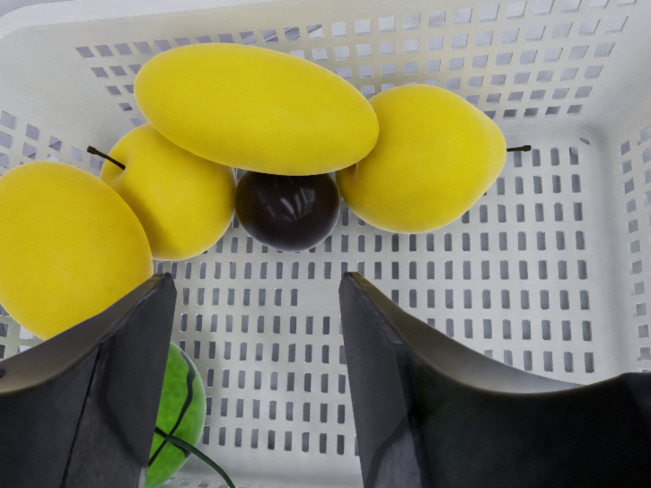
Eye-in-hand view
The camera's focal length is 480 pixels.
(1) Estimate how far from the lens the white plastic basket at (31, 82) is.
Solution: 24.7 cm from the camera.
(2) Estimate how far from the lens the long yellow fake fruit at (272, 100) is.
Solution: 18.9 cm from the camera.
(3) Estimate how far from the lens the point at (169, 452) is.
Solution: 21.3 cm from the camera.
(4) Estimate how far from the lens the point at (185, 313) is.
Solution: 28.3 cm from the camera.
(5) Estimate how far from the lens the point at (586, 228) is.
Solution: 26.3 cm from the camera.
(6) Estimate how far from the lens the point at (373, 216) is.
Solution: 23.4 cm from the camera.
